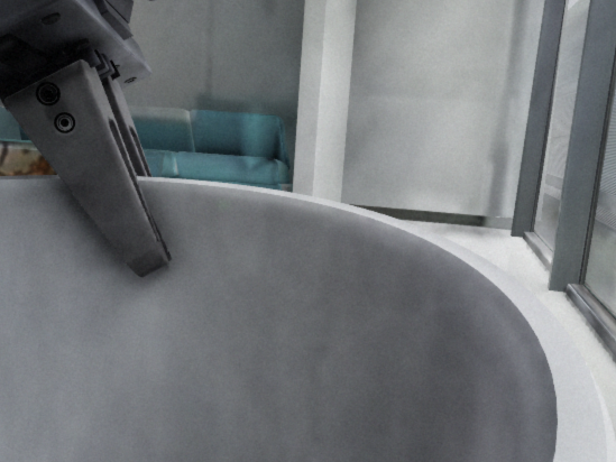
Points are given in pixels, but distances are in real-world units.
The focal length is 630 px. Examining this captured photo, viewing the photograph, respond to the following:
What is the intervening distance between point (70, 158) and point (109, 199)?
1.8cm

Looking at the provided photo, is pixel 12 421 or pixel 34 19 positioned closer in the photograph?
pixel 34 19

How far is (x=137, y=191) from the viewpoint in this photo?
217 millimetres

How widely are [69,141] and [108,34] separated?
38 mm

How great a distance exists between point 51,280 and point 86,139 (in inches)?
2.13

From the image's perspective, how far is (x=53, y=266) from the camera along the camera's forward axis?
223 millimetres

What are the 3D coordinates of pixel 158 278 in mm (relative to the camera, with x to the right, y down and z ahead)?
(-53, 17, 226)

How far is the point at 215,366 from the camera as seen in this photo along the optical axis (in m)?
0.227

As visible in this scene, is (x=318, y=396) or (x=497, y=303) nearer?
(x=497, y=303)

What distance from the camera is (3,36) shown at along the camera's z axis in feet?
0.576

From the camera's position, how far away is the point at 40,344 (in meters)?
0.227

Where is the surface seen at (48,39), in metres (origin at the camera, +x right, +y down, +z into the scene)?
(-0.078, -0.058, 0.193)

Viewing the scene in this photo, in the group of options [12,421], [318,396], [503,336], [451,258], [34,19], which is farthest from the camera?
[12,421]

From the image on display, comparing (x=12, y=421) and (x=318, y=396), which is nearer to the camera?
(x=318, y=396)

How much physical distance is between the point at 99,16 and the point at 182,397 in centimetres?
13.5

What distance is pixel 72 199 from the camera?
220mm

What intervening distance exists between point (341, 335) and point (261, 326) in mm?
34

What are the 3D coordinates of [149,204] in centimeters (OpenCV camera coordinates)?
(-5.5, -0.9, 22.2)

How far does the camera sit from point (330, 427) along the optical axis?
203mm

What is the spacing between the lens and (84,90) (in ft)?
0.664

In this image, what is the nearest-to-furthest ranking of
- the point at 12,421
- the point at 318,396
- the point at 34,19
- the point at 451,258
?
the point at 451,258 < the point at 34,19 < the point at 318,396 < the point at 12,421

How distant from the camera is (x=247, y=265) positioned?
21.6 cm

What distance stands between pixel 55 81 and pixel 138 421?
0.125m
